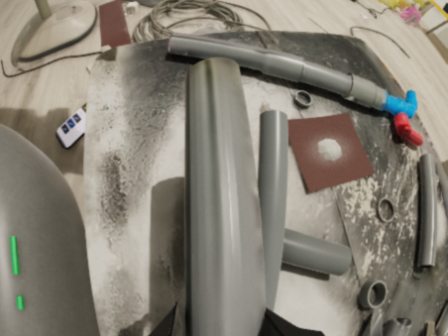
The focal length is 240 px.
Q: Quick sanity check: is the grey pipe at (x=295, y=250) closer than 20 cm to the end effector tips? Reply YES or NO.
A: YES
Q: Compute the distance along the gripper's forward axis from the finger tips to the brown sandpaper at (x=354, y=162). Answer in a sentence.
A: Moving straight along its axis, the tool tip reaches the level of the brown sandpaper at (x=354, y=162) after 13.0 cm.
Q: what sideways move puts the gripper in line with the brown sandpaper at (x=354, y=162)? Answer in a sentence.
A: The TCP must translate sideways to align with the brown sandpaper at (x=354, y=162), by 16.1 cm to the right.
Q: Which one, up or down in the camera frame, makes the tool point straight at the brown sandpaper at (x=354, y=162)? Answer in a sentence.
A: For the jaws to point directly at the brown sandpaper at (x=354, y=162), the camera frame direction is up.
